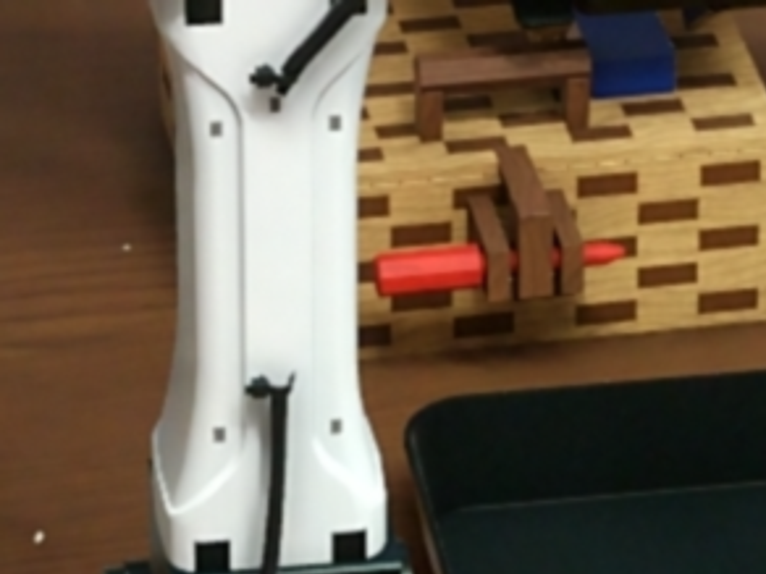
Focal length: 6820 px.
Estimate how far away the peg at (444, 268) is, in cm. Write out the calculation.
Real size ≈ 3.9 cm
Edges: (372, 276), (485, 265)
Apparent size = √((485 − 372)² + (276 − 265)²) = 114 px
Depth = focal length × real size / apparent size = 6820 × 3.9 / 114 = 233.3 cm
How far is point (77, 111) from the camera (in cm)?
254.4
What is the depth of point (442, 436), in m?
2.29
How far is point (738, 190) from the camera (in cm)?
239.6
